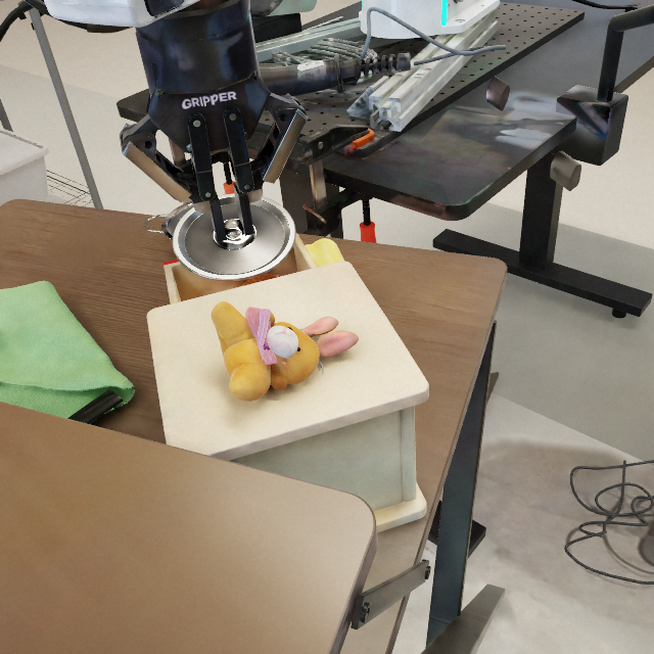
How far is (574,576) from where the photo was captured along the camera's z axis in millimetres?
1166

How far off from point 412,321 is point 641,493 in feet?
2.98

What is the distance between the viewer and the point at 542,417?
145.4cm

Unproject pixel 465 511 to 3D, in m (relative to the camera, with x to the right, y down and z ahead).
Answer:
(0.137, 0.182, 0.673)

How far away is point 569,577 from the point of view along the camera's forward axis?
1.17 meters

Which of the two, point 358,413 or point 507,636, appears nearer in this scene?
point 358,413

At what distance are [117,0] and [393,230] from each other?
1.79 metres

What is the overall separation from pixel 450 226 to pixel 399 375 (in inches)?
69.38

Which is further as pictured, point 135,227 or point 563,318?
point 563,318

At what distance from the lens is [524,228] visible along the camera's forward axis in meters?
1.71

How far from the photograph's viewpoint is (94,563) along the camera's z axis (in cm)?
29.8

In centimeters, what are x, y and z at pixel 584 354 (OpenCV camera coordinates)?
(60.1, 6.3, 159.6)

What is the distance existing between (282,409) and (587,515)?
1.05 m

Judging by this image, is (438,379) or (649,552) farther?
(649,552)

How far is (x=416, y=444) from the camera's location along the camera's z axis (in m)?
0.50

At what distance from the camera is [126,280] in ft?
2.31

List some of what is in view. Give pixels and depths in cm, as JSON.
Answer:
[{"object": "grey cable", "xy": [481, 50], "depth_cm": 80.9}, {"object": "orange toy", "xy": [248, 369], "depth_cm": 37.3}]

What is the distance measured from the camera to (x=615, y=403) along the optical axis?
1468 mm
